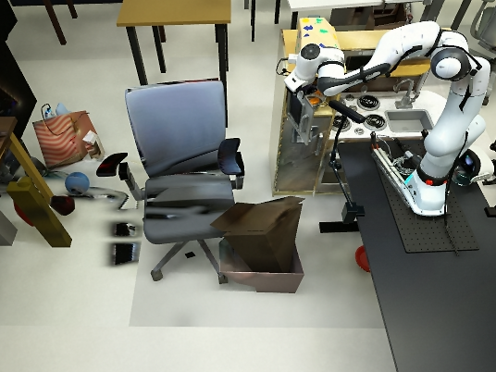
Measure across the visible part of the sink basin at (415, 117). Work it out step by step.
Real size: about 25.8 cm
Edge pixels: (386, 121), (432, 120)
Apparent size = sqrt((432 - 386)^2 + (121 - 120)^2) = 46 px
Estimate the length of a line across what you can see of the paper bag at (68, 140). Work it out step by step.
Real size: about 43.0 cm
Edge pixels: (57, 105), (75, 161)
Apparent size = sqrt((75 - 57)^2 + (161 - 105)^2) = 59 px
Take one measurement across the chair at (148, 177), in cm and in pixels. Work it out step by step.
Real size: about 76.5 cm
Edge pixels: (96, 175), (243, 181)
Apparent size = sqrt((243 - 96)^2 + (181 - 175)^2) = 147 px
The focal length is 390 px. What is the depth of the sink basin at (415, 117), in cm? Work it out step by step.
Distance from the camera = focal length * real size / apparent size = 390 * 25.8 / 46 = 218.7 cm
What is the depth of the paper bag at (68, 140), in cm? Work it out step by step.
Distance from the camera = focal length * real size / apparent size = 390 * 43.0 / 59 = 284.2 cm
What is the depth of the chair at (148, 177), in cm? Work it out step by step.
Distance from the camera = focal length * real size / apparent size = 390 * 76.5 / 147 = 203.0 cm
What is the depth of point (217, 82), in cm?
186.9
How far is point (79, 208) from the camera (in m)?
2.714
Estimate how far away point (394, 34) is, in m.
1.330
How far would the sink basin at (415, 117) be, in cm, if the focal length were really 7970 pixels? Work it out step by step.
Distance from the camera = focal length * real size / apparent size = 7970 * 25.8 / 46 = 4470.1 cm
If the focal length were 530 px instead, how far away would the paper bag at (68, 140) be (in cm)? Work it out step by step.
Distance from the camera = focal length * real size / apparent size = 530 * 43.0 / 59 = 386.3 cm
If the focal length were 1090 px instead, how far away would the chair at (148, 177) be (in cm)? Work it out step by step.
Distance from the camera = focal length * real size / apparent size = 1090 * 76.5 / 147 = 567.2 cm
